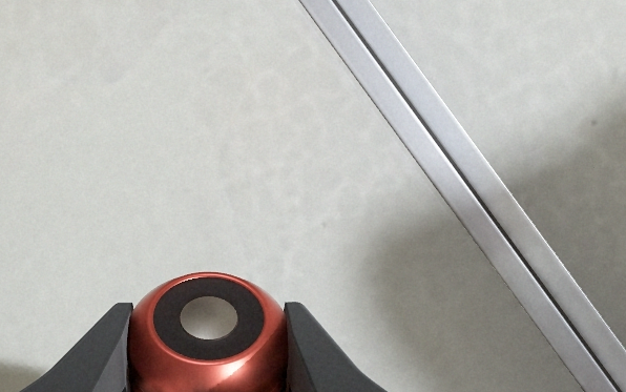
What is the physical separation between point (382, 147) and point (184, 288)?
0.694 feet

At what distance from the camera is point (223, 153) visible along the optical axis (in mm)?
348

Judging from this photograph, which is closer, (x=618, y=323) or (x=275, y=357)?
(x=275, y=357)

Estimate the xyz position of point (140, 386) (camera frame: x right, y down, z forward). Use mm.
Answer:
(-27, 29, 136)

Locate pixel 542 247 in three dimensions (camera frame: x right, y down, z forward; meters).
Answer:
(0.086, 0.019, 0.347)

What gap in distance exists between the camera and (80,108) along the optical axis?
1.140 feet

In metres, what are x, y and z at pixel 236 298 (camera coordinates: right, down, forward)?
(-0.012, 0.017, 0.143)

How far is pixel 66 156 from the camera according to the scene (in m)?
0.349

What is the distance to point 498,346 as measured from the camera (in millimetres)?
351

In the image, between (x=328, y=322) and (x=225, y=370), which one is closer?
(x=225, y=370)

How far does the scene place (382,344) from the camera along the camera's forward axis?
0.352m

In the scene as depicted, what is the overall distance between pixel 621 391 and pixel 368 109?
14.3cm

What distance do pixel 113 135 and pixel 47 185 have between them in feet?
0.112

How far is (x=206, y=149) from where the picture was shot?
0.348 meters

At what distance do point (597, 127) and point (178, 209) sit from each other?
0.532 feet

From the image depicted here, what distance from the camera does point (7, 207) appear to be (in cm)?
35.0

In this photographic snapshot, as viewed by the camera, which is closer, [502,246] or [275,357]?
[275,357]

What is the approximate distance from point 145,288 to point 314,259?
6.9 centimetres

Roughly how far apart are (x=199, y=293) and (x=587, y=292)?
240 mm

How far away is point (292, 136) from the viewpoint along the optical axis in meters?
0.347

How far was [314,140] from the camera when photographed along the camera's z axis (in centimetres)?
34.7
